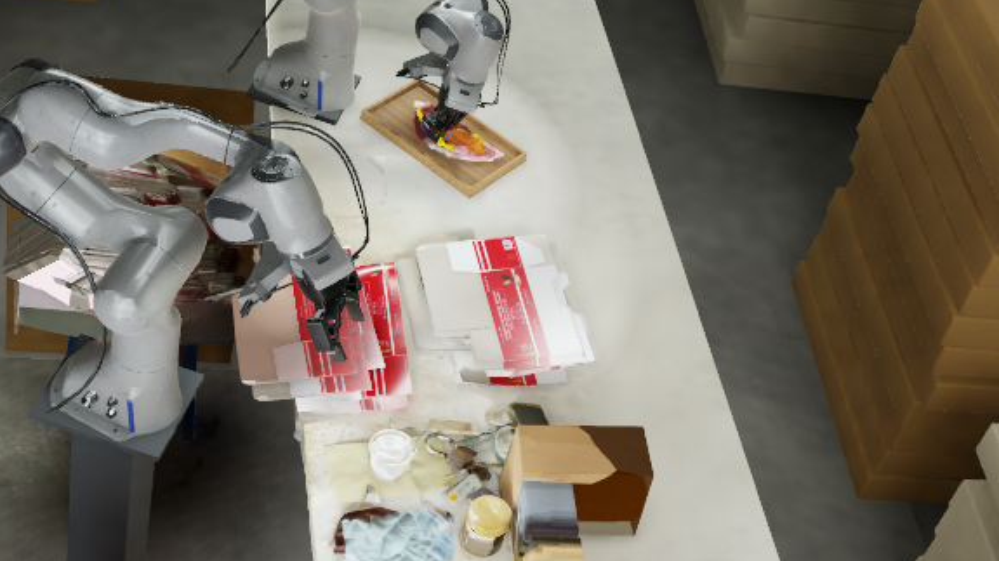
Question: Set the gripper width for the flattened box at (x=463, y=297): how wide is it, in metres? Just the number.
Answer: 0.25

Question: Which is closer: the brown carton at (x=610, y=508), the wooden tray wall at (x=416, y=155)?
Answer: brown carton

Question: depth from camera for the colourful crumpled sheet at (x=480, y=150)
Use metres. Just the number.
Answer: 3.48

Question: What is the direct line distance between the colourful crumpled sheet at (x=480, y=150) and the wooden tray wall at (x=416, y=155), in metres? Just the number.
Answer: 0.14

Question: Let me check the distance from the flattened box at (x=463, y=297) to the brown carton at (x=610, y=508). Use metres. Just the number.
Answer: 0.55

